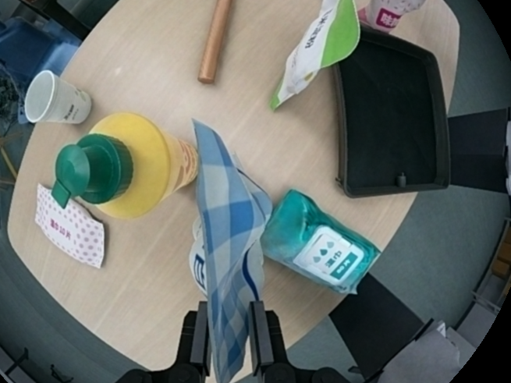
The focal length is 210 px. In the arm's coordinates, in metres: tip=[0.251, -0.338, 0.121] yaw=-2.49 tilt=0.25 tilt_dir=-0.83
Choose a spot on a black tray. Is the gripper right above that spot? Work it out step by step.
Black tray: pixel (407, 112)
Spot straight below the gripper: (232, 217)
Gap right in the picture ≈ 0.323 m
Gap up in the picture ≈ 0.176 m
Picture right, in the arm's axes = (cos(yaw), sin(yaw)) = (cos(-2.49), sin(-2.49)) = (-0.795, -0.606)
Picture up, in the arm's axes = (-sin(yaw), cos(yaw)) = (0.606, -0.795)
Move = gap right * picture right + gap up * picture up = 0.323 * (-0.795, -0.606) + 0.176 * (0.606, -0.795) = (-0.150, -0.336) m
Target = tip + move = (0.251, -0.338) + (-0.150, -0.336) = (0.101, -0.674) m
Length of the move = sqrt((-0.150)^2 + (-0.336)^2) = 0.368 m
Lined up (within 0.02 m)? 0.368 >= 0.02, so no
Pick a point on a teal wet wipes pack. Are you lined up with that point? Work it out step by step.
Teal wet wipes pack: pixel (331, 257)
Spot straight below the gripper: (232, 217)
Gap right in the picture ≈ 0.135 m
Gap up in the picture ≈ -0.046 m
Picture right, in the arm's axes = (cos(yaw), sin(yaw)) = (cos(-2.49), sin(-2.49)) = (-0.795, -0.606)
Picture up, in the arm's axes = (-sin(yaw), cos(yaw)) = (0.606, -0.795)
Move = gap right * picture right + gap up * picture up = 0.135 * (-0.795, -0.606) + (-0.046) * (0.606, -0.795) = (-0.135, -0.045) m
Target = tip + move = (0.251, -0.338) + (-0.135, -0.045) = (0.116, -0.383) m
Length of the move = sqrt((-0.135)^2 + (-0.045)^2) = 0.142 m
Lined up (within 0.02 m)? 0.142 >= 0.02, so no
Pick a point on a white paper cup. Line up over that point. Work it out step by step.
White paper cup: pixel (40, 102)
Spot straight below the gripper: (232, 217)
Gap right in the picture ≈ -0.299 m
Gap up in the picture ≈ 0.178 m
Picture right, in the arm's axes = (cos(yaw), sin(yaw)) = (cos(-2.49), sin(-2.49)) = (-0.795, -0.606)
Picture up, in the arm's axes = (-sin(yaw), cos(yaw)) = (0.606, -0.795)
Move = gap right * picture right + gap up * picture up = -0.299 * (-0.795, -0.606) + 0.178 * (0.606, -0.795) = (0.346, 0.040) m
Target = tip + move = (0.251, -0.338) + (0.346, 0.040) = (0.597, -0.298) m
Length of the move = sqrt(0.346^2 + 0.040^2) = 0.348 m
Lined up before moving (within 0.02 m)? 0.348 >= 0.02, so no
